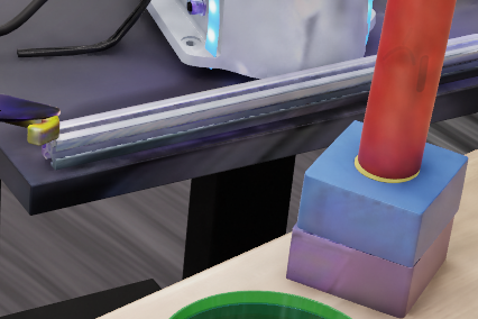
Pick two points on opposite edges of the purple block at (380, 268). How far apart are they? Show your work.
True span ≈ 9.4 cm
Edge pixels: (286, 272), (439, 267)
Span in the image = sqrt((439 - 286)^2 + (272 - 267)^2) = 153 px
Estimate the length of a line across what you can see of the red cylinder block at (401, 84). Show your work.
True span ≈ 3.7 cm
Edge pixels: (372, 79), (436, 92)
Span in the image = sqrt((436 - 372)^2 + (92 - 79)^2) = 65 px
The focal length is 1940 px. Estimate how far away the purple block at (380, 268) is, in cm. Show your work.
Distance = focal length * true span / span in the image = 1940 * 9.4 / 153 = 119.2 cm
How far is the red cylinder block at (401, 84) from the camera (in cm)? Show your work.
Distance = focal length * true span / span in the image = 1940 * 3.7 / 65 = 110.4 cm
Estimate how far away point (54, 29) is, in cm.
163.3
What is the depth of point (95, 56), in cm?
159.9
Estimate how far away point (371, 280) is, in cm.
114.2
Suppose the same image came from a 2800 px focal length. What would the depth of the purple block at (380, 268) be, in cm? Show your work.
Distance = focal length * true span / span in the image = 2800 * 9.4 / 153 = 172.0 cm
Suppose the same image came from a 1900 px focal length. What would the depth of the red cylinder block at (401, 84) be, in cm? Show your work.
Distance = focal length * true span / span in the image = 1900 * 3.7 / 65 = 108.2 cm
